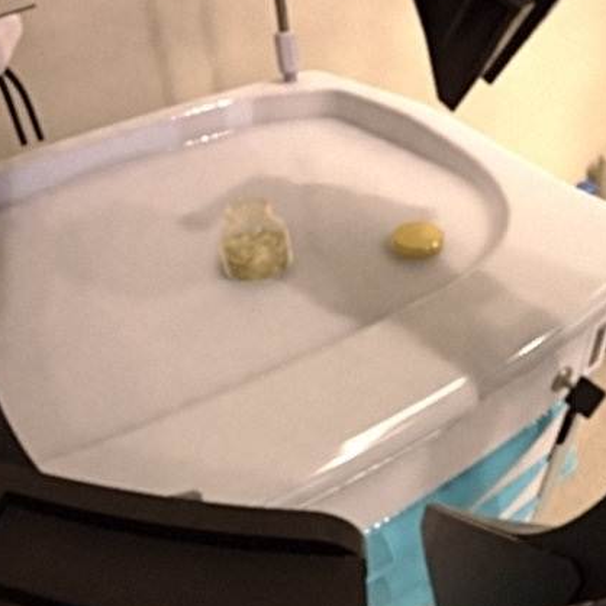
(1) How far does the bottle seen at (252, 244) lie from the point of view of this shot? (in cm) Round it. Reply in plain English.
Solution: Along the camera's viewing axis, the bottle seen at (252, 244) is 34 cm out.
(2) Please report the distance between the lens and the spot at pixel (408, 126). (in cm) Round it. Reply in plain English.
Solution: Looking through the camera, the spot at pixel (408, 126) is about 49 cm away.
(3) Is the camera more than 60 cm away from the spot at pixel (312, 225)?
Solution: No.
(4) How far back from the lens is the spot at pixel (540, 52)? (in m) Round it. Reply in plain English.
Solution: The spot at pixel (540, 52) has a depth from the camera of 1.02 m.
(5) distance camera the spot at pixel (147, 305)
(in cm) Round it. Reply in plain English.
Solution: Measured from the camera, the spot at pixel (147, 305) is 35 cm away.
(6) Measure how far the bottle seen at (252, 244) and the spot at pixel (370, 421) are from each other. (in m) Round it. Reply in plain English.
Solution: The direct distance between the bottle seen at (252, 244) and the spot at pixel (370, 421) works out to 0.15 m.
